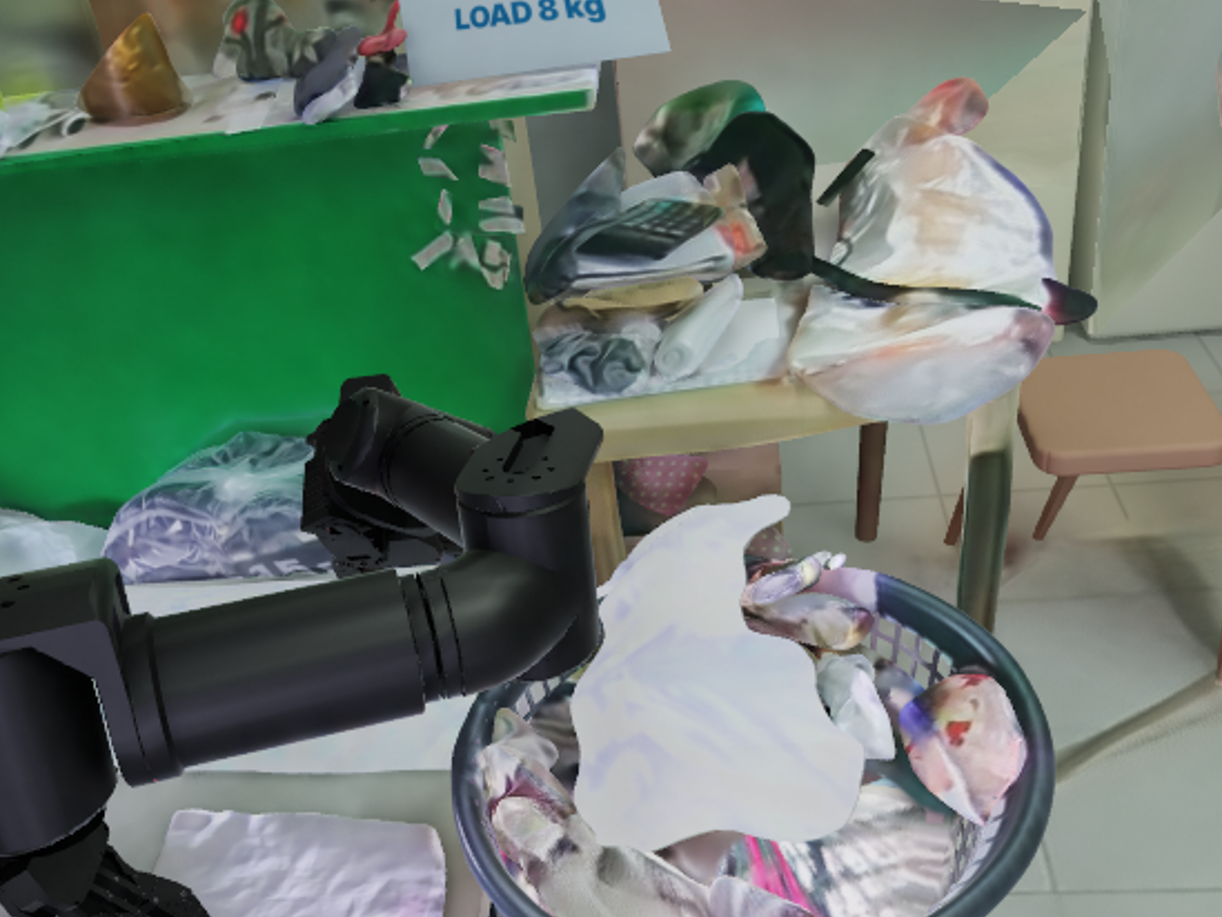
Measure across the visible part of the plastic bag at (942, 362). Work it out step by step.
Real size ≈ 26.5 cm
Opposite edges: (790, 346), (1030, 372)
Size in pixels = √((1030 − 790)² + (372 − 346)²) = 241 px
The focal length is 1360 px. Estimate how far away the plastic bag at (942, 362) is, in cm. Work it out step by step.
Distance from the camera = focal length × real size ÷ size in pixels = 1360 × 26.5 ÷ 241 = 149.5 cm
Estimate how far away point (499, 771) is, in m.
1.041
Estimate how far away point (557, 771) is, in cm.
112.8
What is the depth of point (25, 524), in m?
1.825
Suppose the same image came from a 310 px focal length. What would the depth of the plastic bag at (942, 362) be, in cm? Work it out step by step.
Distance from the camera = focal length × real size ÷ size in pixels = 310 × 26.5 ÷ 241 = 34.1 cm
